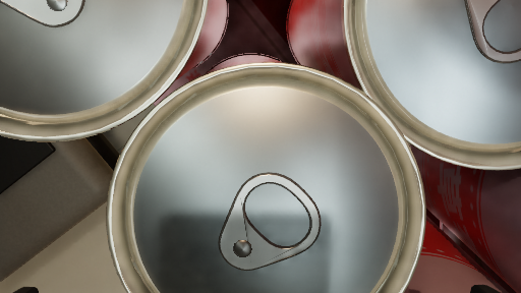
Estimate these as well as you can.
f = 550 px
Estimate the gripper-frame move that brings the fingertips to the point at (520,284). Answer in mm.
right: 79, then down: 27, then forward: 39
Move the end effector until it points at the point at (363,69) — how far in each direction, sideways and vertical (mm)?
right: 28, then up: 39
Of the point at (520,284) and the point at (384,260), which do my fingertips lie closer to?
point at (384,260)
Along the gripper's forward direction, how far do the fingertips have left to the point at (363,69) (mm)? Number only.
43
